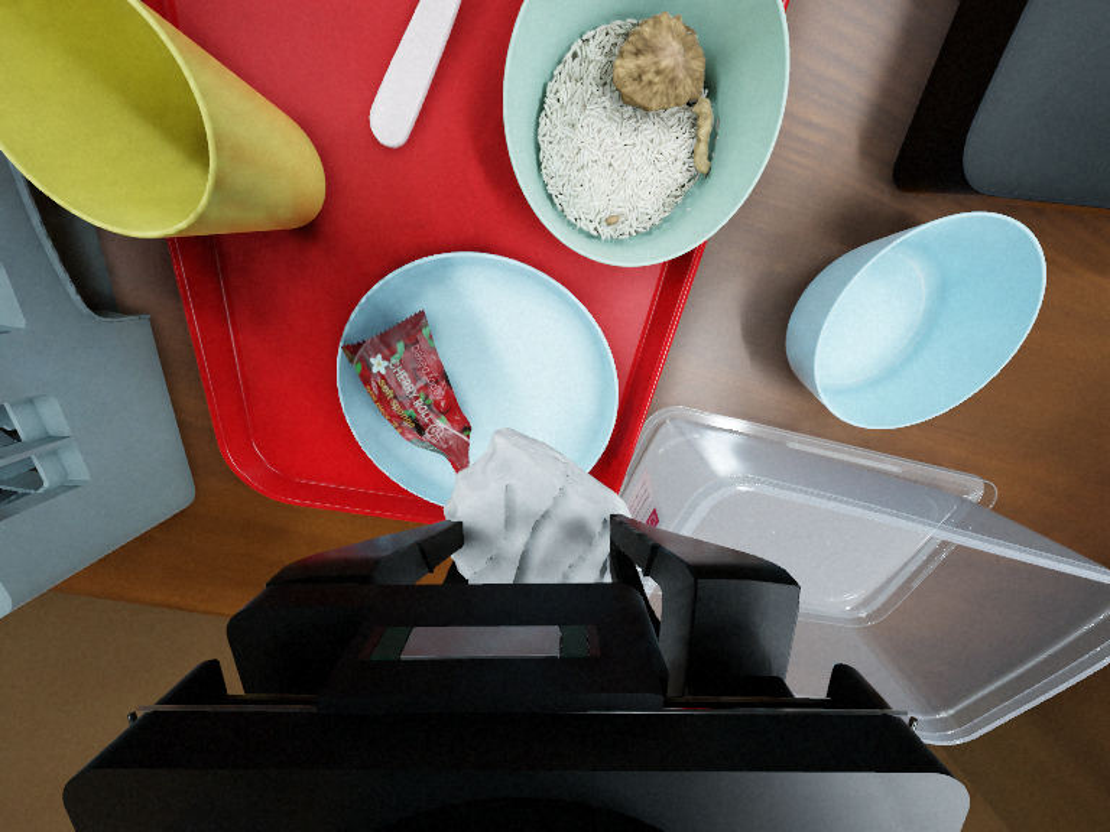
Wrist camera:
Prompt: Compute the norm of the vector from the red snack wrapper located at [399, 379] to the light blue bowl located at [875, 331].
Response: 32.9 cm

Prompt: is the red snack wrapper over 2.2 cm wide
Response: yep

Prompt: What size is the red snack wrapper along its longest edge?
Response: 9.2 cm

